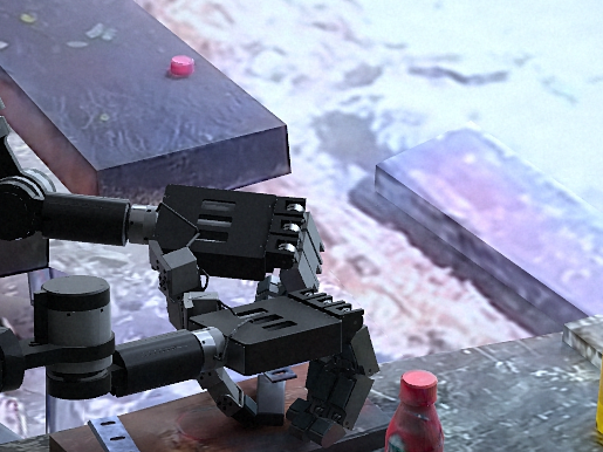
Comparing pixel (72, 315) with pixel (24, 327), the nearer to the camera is pixel (72, 315).
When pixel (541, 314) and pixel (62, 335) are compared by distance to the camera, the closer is pixel (62, 335).
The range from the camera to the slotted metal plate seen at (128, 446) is 282 centimetres.
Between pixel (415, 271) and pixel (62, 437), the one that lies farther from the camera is pixel (415, 271).
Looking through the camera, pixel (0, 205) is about 293 centimetres away.
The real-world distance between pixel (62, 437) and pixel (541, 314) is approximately 199 centimetres.
